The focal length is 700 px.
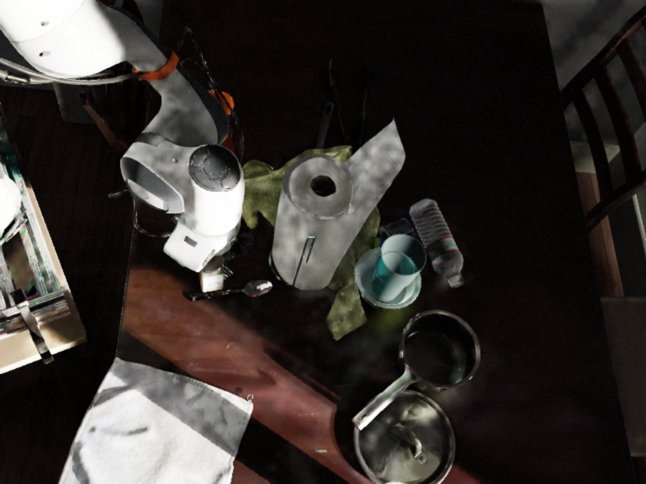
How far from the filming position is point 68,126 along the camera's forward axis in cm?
238.8

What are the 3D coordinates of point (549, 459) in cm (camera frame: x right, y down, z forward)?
(43.3, 41.5, 134.2)

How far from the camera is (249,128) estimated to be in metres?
1.578

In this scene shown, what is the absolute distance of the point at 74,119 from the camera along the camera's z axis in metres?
2.380

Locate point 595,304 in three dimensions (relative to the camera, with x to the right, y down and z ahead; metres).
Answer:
(0.586, 0.135, 1.509)

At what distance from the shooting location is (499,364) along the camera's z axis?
1.414 meters

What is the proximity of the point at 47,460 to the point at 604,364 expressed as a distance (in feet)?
4.733

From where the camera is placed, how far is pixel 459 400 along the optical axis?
1368 millimetres

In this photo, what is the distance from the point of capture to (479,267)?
4.944 feet

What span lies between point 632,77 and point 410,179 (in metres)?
0.697

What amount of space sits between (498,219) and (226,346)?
2.187 feet

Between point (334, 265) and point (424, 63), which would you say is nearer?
point (334, 265)

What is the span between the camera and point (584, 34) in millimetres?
2022

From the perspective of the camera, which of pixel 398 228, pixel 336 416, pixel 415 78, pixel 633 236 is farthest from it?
pixel 633 236

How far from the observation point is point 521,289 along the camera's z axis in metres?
1.499

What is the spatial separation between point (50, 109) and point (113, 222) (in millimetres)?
495

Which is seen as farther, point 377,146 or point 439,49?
point 439,49

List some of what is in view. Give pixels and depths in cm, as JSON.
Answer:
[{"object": "chair", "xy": [592, 70], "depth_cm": 192.3}, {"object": "spoon", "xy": [251, 291], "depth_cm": 140.3}, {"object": "teal cup", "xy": [404, 250], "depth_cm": 136.7}, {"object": "clear plastic bottle", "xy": [426, 209], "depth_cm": 147.8}, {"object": "paper towel roll", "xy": [362, 183], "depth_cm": 140.3}, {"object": "steel saucepan", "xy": [427, 338], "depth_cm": 141.2}]
